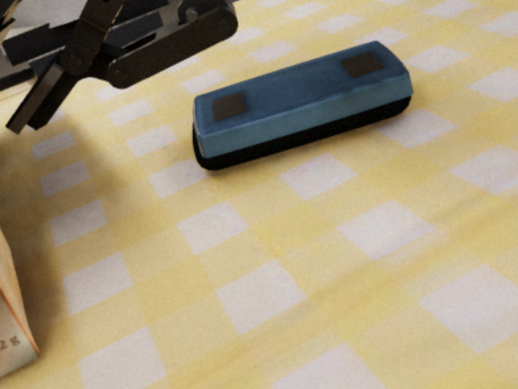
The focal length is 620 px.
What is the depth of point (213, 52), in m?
0.470
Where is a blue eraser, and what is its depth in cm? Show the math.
Pixel: (311, 92)
Endpoints: (192, 137), (407, 71)
Span in pixels = sqrt((407 - 192)**2 + (137 - 71)**2) = 225 px
True span ~ 10.7 cm
Depth = focal length * true span / span in pixels = 620 * 10.7 / 225 = 29.5 cm
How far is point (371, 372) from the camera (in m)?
0.182
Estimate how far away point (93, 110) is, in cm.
43.7
